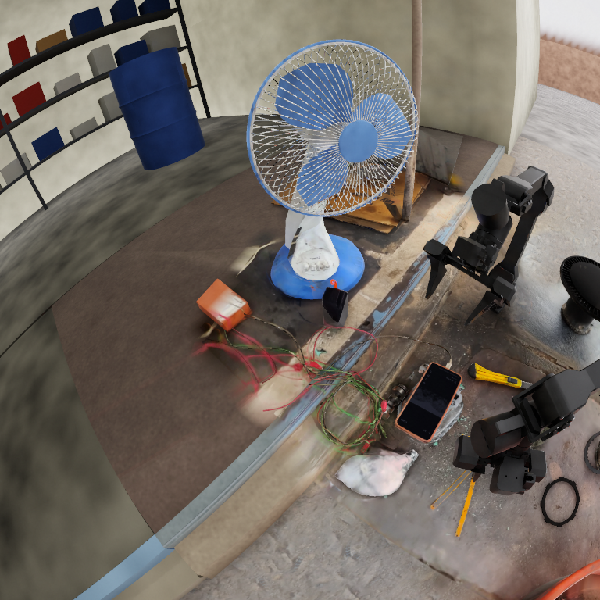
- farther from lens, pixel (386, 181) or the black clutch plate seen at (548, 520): Pixel (386, 181)
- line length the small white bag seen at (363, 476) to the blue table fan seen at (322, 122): 724 millimeters
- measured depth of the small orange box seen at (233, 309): 771 millimeters
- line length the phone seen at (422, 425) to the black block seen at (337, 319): 286 millimeters
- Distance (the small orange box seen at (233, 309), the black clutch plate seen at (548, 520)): 930 millimeters
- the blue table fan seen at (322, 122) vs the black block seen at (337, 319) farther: The black block
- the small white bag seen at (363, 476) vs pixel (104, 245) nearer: The small white bag seen at (363, 476)
